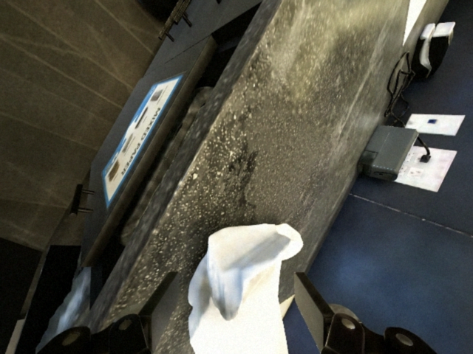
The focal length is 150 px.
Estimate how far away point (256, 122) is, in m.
0.16
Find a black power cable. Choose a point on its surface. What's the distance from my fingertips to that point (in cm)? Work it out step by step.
Where the fingertips would meet: pixel (236, 273), depth ≈ 12.7 cm
Black power cable: pixel (389, 108), depth ≈ 52.6 cm
Forward = object depth - fingertip depth = 52.6 - 12.7 = 39.9 cm
Right of the fingertips ≈ 52.3 cm
Down from the fingertips ≈ -31.5 cm
Straight-line distance = √(forward² + right² + down²) = √(39.9² + 52.3² + (-31.5)²) = 72.9 cm
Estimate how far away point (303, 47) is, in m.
0.17
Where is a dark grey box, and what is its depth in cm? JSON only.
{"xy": [381, 162], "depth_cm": 46.2}
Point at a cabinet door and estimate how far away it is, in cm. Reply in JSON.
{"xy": [166, 103], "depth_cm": 28.1}
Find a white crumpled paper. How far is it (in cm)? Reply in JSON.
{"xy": [224, 317], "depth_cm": 8.6}
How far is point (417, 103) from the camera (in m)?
0.55
